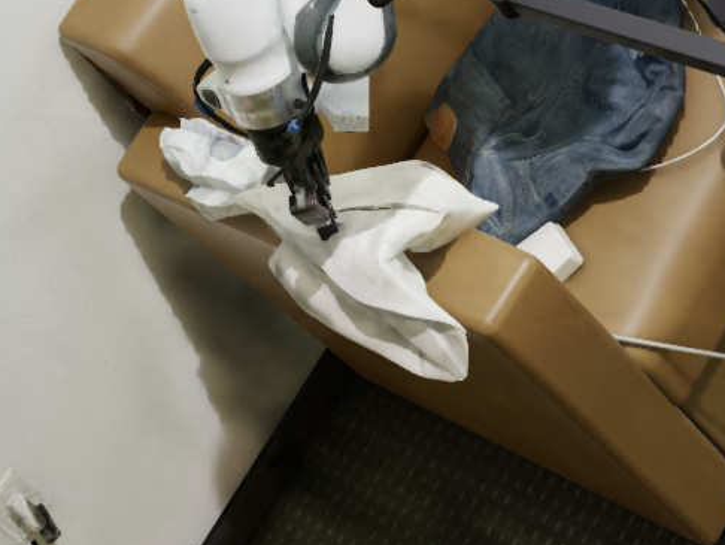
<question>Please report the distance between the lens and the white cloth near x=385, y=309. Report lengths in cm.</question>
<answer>200 cm</answer>
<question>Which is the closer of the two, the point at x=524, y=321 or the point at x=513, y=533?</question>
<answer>The point at x=524, y=321</answer>
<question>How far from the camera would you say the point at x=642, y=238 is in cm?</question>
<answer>227 cm</answer>
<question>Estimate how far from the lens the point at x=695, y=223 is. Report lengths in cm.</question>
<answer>225 cm</answer>
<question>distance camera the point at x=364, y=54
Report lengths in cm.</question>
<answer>177 cm</answer>
